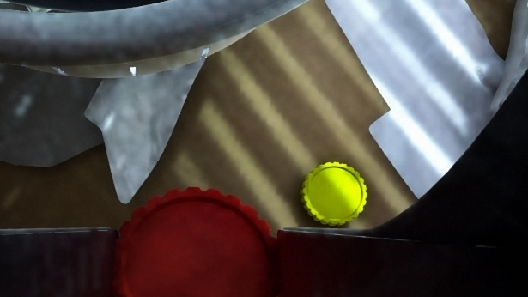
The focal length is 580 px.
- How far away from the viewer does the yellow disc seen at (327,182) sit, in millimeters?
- 302 millimeters
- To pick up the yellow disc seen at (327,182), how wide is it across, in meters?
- 0.033 meters
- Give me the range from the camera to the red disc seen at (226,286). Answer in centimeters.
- 11.0 centimeters
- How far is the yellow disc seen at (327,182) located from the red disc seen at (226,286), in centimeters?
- 19.8 centimeters
